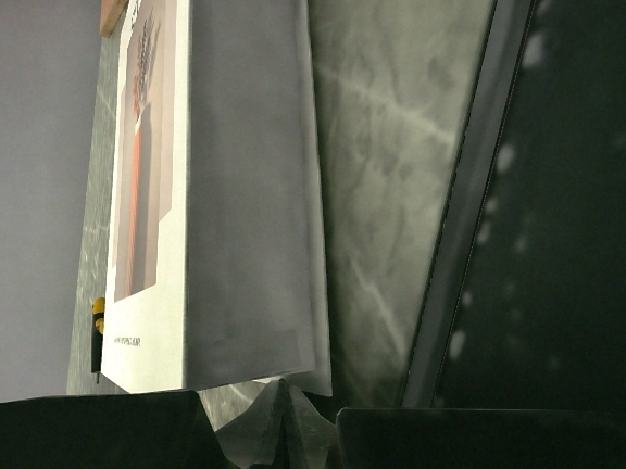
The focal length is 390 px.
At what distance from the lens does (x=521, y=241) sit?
77mm

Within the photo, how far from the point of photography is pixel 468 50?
9.1 centimetres

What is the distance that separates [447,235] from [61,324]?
0.778m

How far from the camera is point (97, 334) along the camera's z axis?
39.0 cm

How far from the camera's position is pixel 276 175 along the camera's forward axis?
123 mm

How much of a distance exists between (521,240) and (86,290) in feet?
2.084

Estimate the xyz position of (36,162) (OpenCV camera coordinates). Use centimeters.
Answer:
(-45.1, -11.8, 60.2)

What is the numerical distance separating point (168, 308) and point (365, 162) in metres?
0.069

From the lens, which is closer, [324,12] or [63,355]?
[324,12]

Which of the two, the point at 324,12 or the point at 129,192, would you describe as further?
the point at 129,192

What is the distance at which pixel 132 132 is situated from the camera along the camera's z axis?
7.41 inches

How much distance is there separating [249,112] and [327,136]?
27 mm

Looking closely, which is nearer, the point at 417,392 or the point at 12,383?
the point at 417,392

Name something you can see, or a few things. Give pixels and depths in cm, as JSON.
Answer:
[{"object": "white book", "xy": [229, 188], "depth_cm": 11.2}]

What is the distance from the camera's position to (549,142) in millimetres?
74

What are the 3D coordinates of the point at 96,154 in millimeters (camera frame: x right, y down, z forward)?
(-341, -125, 585)

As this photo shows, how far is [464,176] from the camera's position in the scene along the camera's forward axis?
3.73 inches

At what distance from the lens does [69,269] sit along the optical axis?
2.178ft
